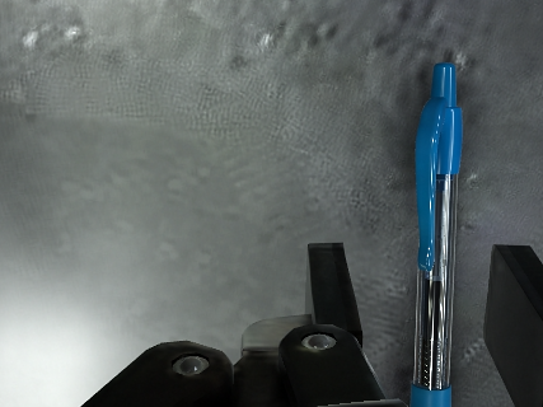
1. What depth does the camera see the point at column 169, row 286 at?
Approx. 238 mm.
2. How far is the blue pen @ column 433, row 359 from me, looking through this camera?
Approx. 231 mm.
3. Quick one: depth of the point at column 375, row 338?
Approx. 242 mm.
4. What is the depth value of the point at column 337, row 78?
Approx. 231 mm.
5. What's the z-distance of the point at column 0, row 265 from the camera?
Approx. 236 mm.
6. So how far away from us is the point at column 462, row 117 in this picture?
Approx. 233 mm.
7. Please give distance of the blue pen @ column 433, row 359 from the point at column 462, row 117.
Approx. 66 mm.
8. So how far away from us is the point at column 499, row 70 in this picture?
Approx. 232 mm.
